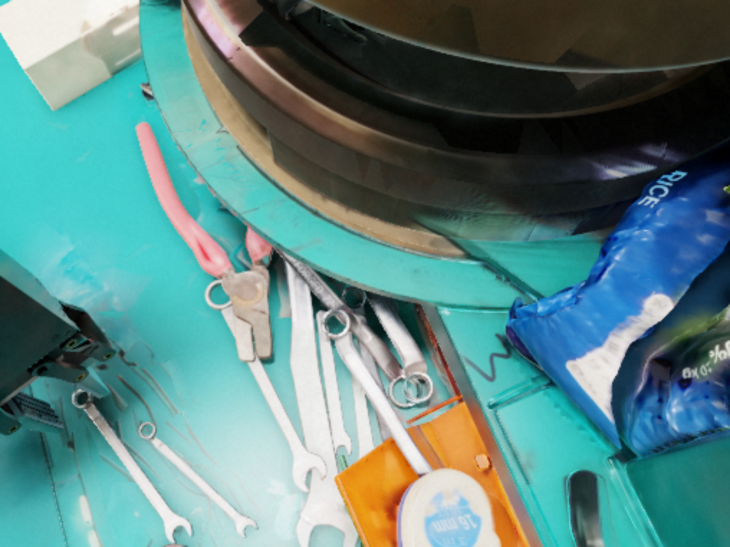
* **distance from camera to the silver open end spanner near (303,359):** 52.8 centimetres
* **distance camera to the pink handled pliers near (257,315):** 52.9 centimetres
* **the flat spanner near (338,438)/point (464,7) farther from lens:** the flat spanner near (338,438)
* **depth reading for point (75,23):** 56.7 centimetres
* **point (339,183) distance from lens:** 39.5 centimetres
